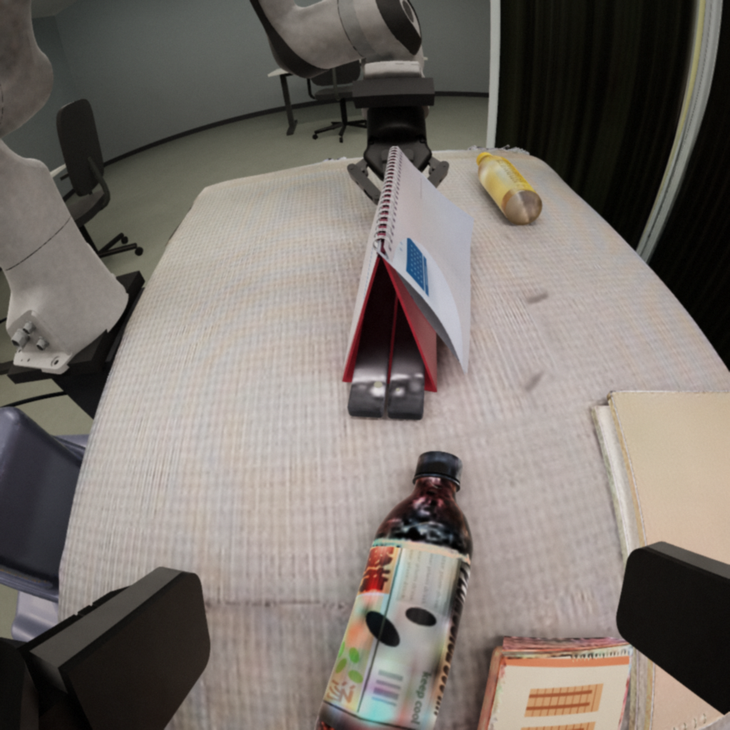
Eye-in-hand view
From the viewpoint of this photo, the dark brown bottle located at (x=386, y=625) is 15 cm away.
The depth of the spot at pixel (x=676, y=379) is 28 cm.
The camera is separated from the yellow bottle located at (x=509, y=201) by 43 cm.
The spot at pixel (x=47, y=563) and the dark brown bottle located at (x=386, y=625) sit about 46 cm from each other.
